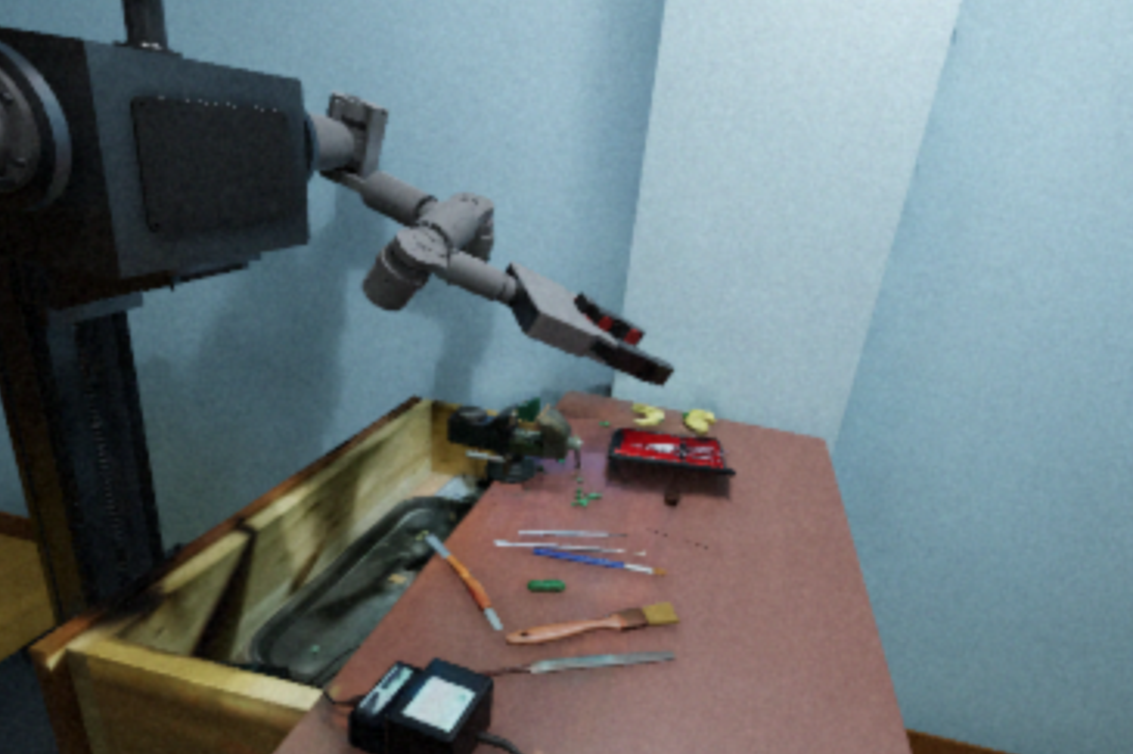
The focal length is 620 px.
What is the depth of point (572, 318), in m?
0.95
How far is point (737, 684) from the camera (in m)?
0.62
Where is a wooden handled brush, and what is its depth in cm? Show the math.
Position in the image: (609, 622)
Endpoints: (506, 642), (672, 612)
Size in pixels = sqrt((672 - 506)^2 + (642 - 612)^2) = 169 px
True size: about 18.4 cm
Depth = focal length * true size / size in pixels = 620 * 18.4 / 169 = 67.5 cm
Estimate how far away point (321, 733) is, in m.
0.51
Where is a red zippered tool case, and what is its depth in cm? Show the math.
Position in the image: (625, 445)
Endpoints: (611, 442), (722, 457)
Size in pixels = sqrt((722 - 611)^2 + (457 - 442)^2) = 112 px
True size: about 19.6 cm
Depth = focal length * true size / size in pixels = 620 * 19.6 / 112 = 108.5 cm
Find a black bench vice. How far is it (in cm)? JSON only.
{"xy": [460, 426], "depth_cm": 91.1}
